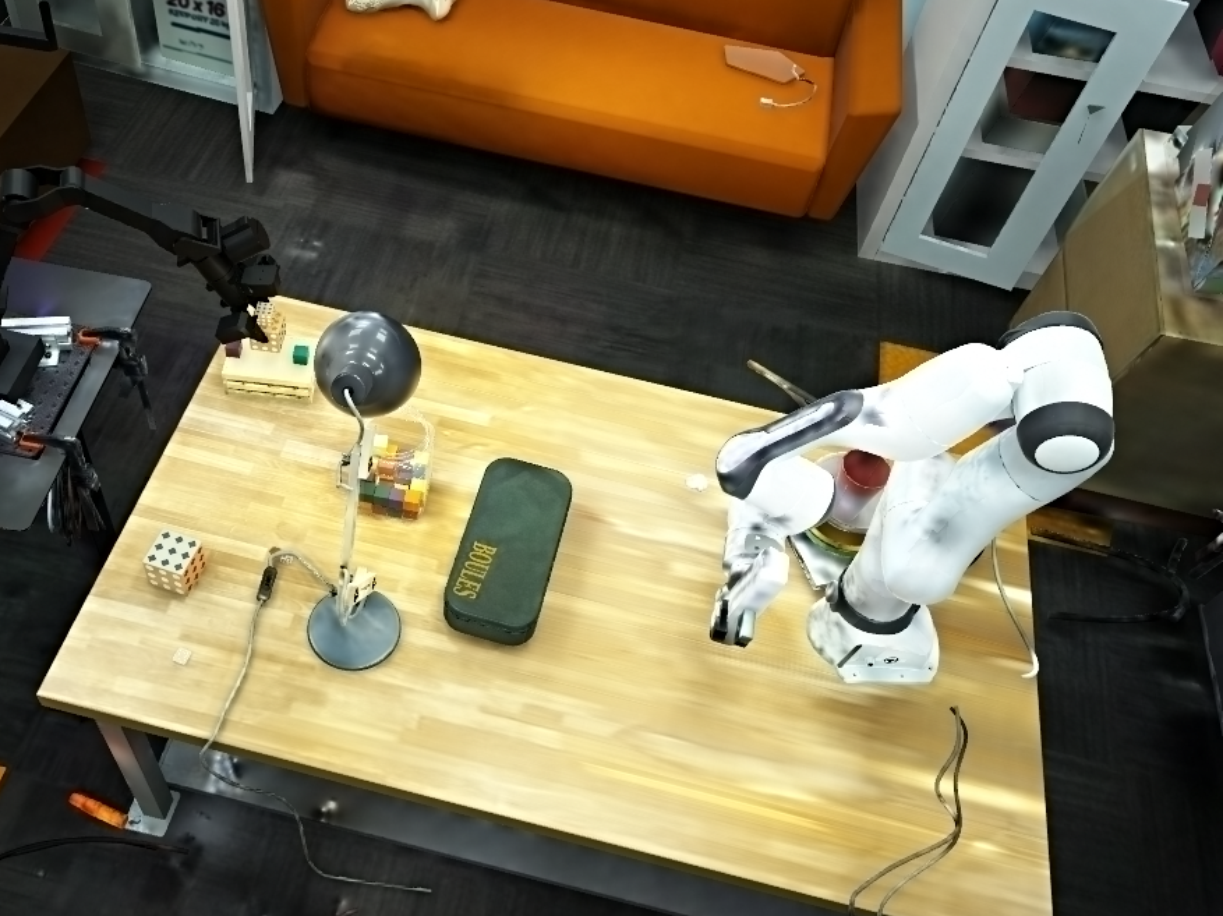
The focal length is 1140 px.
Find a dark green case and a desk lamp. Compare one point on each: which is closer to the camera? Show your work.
Dark green case: at (519, 531), depth: about 191.2 cm
Desk lamp: at (361, 365), depth: about 156.1 cm
Comparison: 156.1 < 191.2
Closer to the camera: desk lamp
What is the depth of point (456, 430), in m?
2.12
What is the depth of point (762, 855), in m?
1.70
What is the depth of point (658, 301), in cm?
340.2
